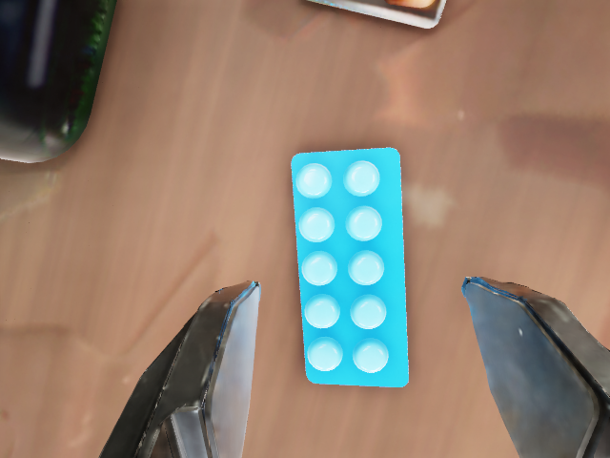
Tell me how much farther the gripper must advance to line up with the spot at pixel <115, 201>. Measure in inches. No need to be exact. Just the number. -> 2
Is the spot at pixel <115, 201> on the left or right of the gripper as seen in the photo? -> left
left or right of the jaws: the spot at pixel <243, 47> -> left
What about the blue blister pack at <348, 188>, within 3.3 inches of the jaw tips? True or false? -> true
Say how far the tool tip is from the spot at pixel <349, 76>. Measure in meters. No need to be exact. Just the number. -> 0.09
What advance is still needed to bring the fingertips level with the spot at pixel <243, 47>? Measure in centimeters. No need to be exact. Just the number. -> 8
